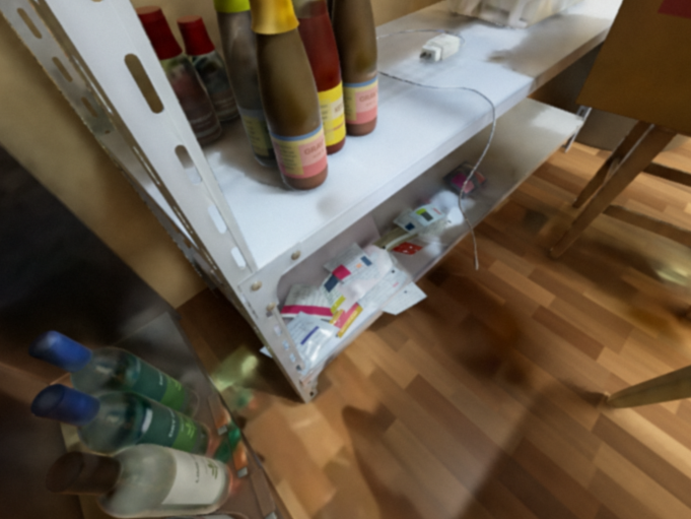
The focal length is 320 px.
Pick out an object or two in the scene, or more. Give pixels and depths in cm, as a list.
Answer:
- stool (652,141): 54.8 cm
- sauce bottle (306,167): 36.1 cm

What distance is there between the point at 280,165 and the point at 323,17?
150mm

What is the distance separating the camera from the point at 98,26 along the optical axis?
0.488 ft

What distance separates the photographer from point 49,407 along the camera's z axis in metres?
0.33

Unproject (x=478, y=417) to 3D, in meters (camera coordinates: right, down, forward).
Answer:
(0.264, 0.312, 0.620)

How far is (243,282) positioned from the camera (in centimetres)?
31.0

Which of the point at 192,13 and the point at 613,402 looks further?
the point at 613,402

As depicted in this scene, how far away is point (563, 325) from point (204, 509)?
2.558ft

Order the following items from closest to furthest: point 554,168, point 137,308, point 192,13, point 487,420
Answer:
point 192,13 → point 487,420 → point 137,308 → point 554,168

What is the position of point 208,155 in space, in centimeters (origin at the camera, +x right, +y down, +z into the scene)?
(-18.6, -14.2, 45.0)

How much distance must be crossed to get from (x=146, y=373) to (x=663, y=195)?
1.39 meters

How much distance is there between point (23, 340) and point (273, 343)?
1.653 feet

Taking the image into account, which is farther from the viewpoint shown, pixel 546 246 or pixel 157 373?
pixel 546 246

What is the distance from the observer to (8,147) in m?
0.46

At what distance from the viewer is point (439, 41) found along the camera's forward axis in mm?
591

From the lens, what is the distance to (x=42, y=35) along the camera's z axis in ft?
1.33

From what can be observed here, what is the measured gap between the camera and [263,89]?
30.6cm

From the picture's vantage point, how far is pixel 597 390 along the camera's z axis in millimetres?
631
